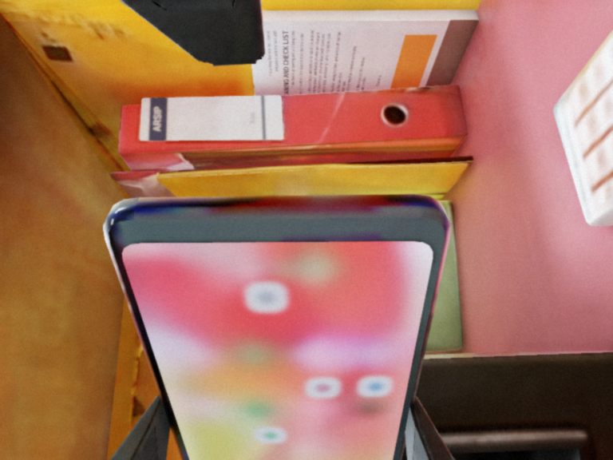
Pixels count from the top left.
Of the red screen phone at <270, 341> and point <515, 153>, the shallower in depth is the red screen phone at <270, 341>.
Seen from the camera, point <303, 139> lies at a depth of 0.483 meters.
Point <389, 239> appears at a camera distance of 0.109 meters.
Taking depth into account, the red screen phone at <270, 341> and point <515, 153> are 0.311 meters apart.
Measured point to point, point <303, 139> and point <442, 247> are 0.385 meters apart.
